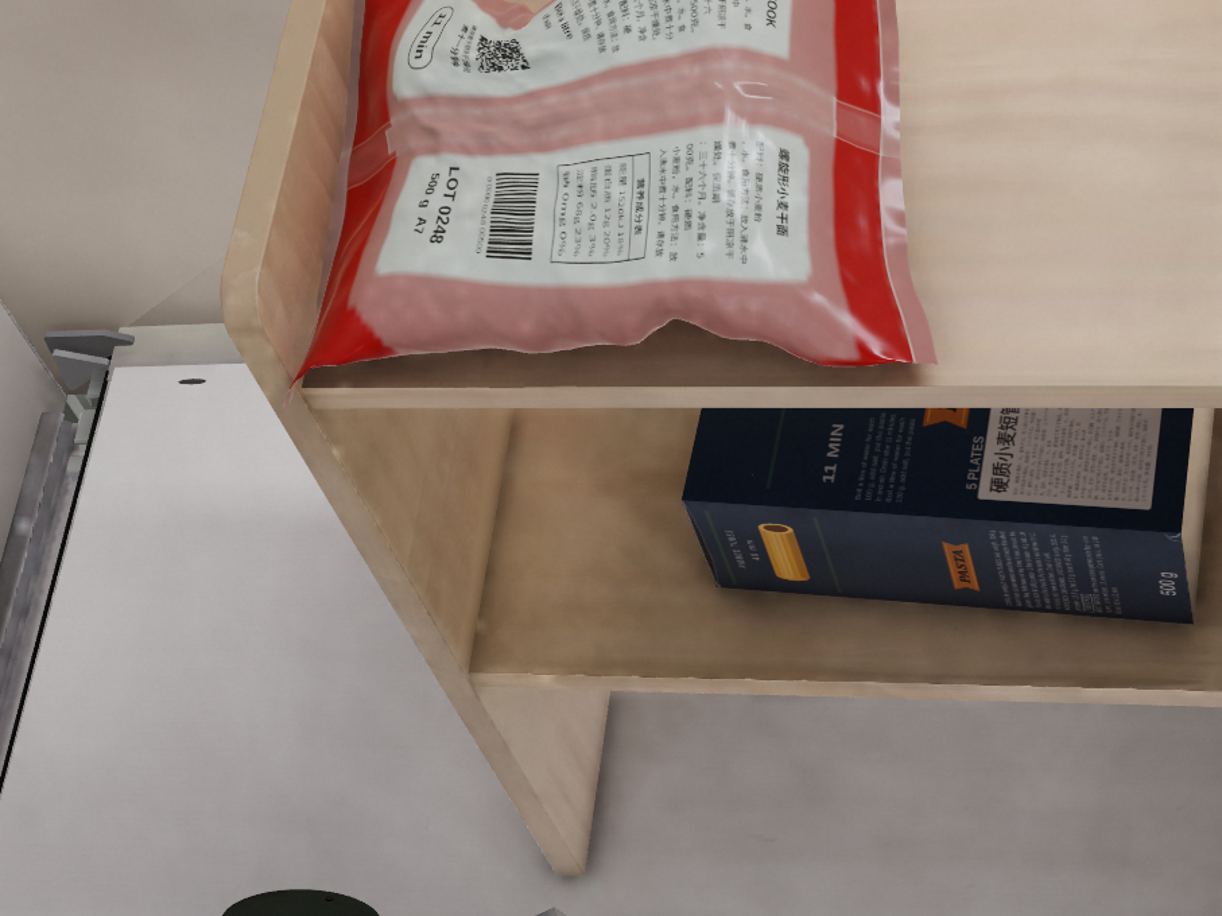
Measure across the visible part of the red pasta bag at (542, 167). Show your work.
True size ~ 20.7 cm
Edge pixels: (336, 181), (899, 143)
Size in pixels = sqrt((899 - 336)**2 + (181 - 143)**2) = 564 px
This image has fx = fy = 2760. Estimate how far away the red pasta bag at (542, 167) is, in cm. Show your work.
Distance = focal length * true size / size in pixels = 2760 * 20.7 / 564 = 101.3 cm
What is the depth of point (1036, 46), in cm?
97.4
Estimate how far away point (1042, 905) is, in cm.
123.0
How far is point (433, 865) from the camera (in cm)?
131.8
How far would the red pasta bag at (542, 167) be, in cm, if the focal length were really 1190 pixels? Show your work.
Distance = focal length * true size / size in pixels = 1190 * 20.7 / 564 = 43.7 cm
